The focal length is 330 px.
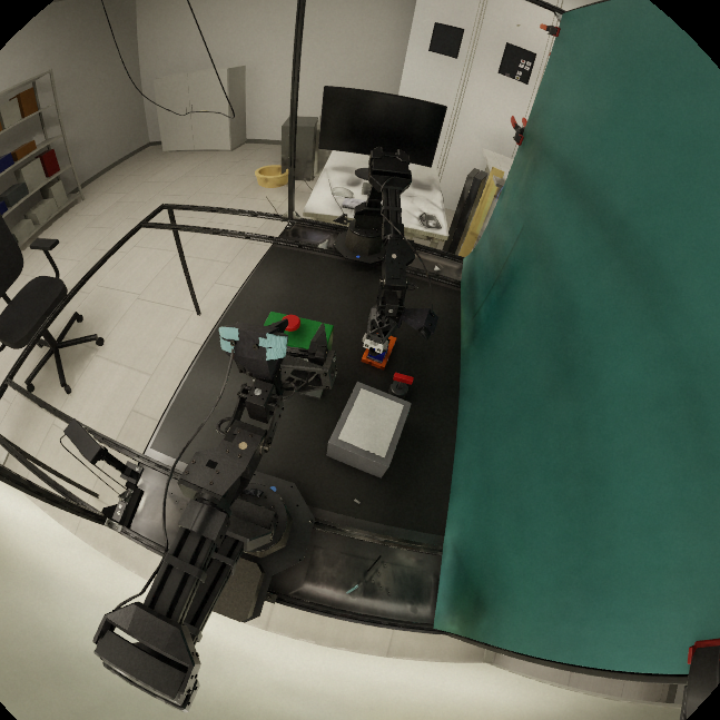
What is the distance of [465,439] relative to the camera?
28.62 inches

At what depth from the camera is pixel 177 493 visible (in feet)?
1.95

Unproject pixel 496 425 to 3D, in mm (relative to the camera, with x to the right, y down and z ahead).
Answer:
(278, 130, 621)

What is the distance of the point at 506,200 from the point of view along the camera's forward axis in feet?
2.87

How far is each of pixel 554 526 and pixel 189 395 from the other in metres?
0.79

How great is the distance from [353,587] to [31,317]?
1.89 meters

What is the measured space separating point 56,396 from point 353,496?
1905mm

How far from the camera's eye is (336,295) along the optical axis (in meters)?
1.00

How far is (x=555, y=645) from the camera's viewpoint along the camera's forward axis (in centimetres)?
21.9

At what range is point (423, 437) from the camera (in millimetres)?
757

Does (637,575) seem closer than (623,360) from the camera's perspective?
Yes

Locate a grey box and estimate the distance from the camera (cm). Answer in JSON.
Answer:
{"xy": [363, 456], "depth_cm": 62.8}

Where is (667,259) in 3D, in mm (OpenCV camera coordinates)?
(335, -114, 239)

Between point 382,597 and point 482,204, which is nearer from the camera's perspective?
point 382,597

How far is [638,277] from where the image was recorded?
0.953 ft

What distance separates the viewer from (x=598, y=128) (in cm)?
36.9

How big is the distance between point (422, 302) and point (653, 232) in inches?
31.21

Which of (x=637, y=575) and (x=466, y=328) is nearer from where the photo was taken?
(x=637, y=575)
